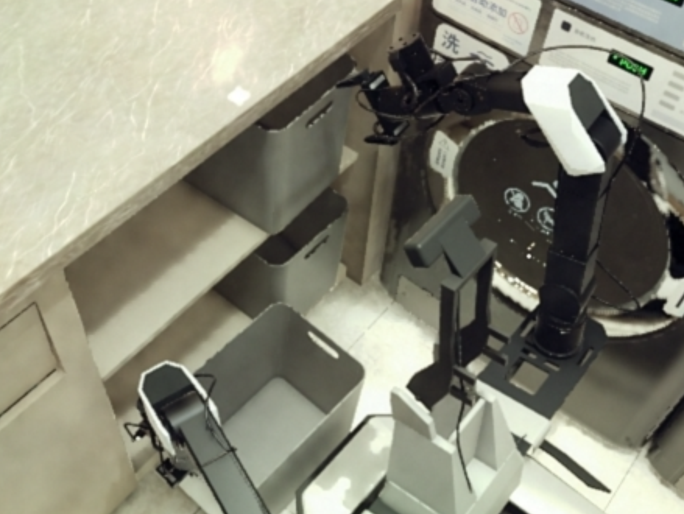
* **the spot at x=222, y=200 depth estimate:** 1.62m
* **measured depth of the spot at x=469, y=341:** 1.08m
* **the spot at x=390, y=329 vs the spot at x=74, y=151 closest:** The spot at x=74, y=151
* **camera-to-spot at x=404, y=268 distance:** 1.91m
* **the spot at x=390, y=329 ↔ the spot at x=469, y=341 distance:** 0.93m
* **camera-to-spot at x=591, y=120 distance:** 1.10m
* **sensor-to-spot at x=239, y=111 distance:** 1.21m
